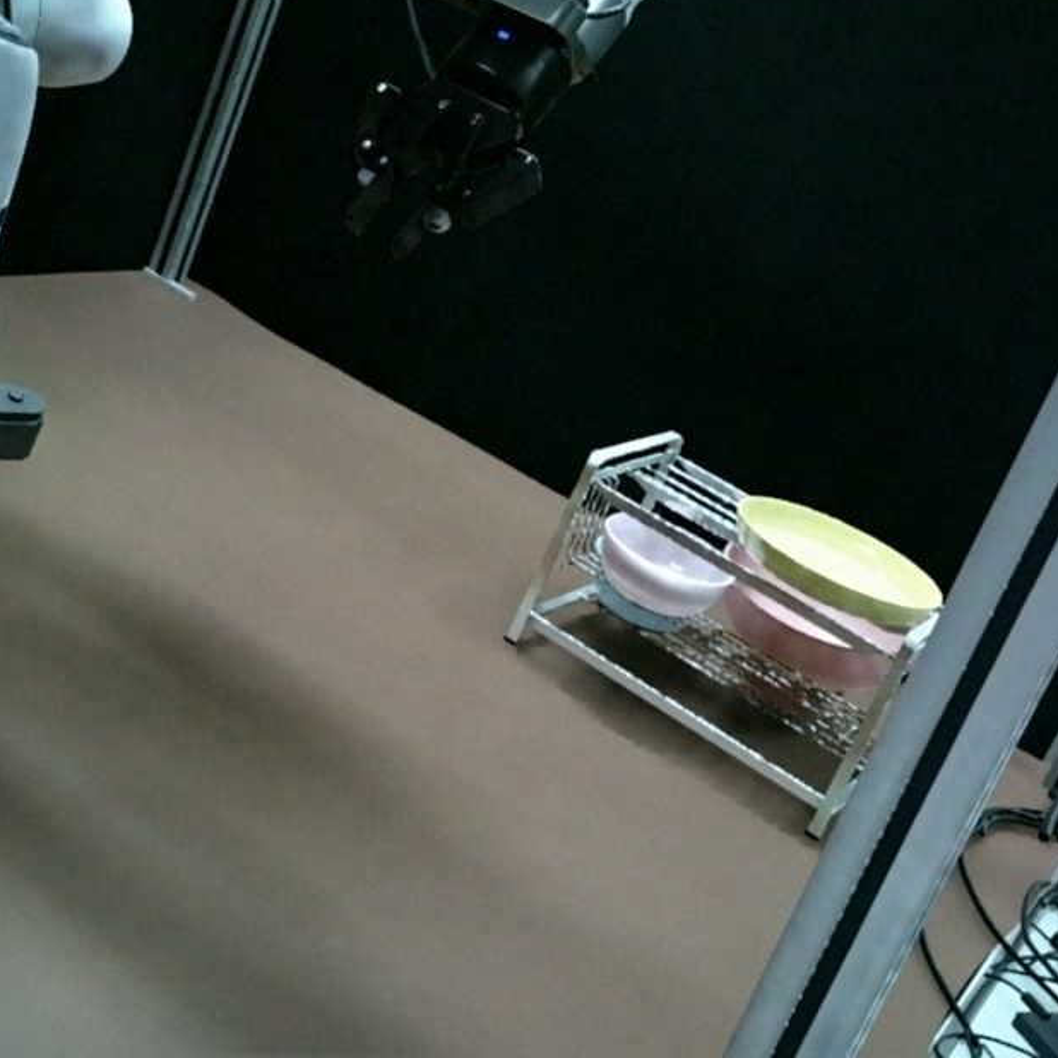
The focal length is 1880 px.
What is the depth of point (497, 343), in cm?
207.2
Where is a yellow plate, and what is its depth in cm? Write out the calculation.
Location: (814, 565)
Edges: (736, 515), (931, 612)
Apparent size = √((931 - 736)² + (612 - 515)²) = 218 px
Physical size ≈ 17.3 cm
Depth = focal length · physical size / apparent size = 1880 · 17.3 / 218 = 149.2 cm
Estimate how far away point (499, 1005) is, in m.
1.155
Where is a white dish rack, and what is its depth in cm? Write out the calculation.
Location: (646, 517)
Edges: (561, 518), (878, 723)
Apparent size = √((878 - 561)² + (723 - 518)²) = 378 px
Physical size ≈ 31.0 cm
Depth = focal length · physical size / apparent size = 1880 · 31.0 / 378 = 154.2 cm
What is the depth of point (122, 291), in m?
2.147
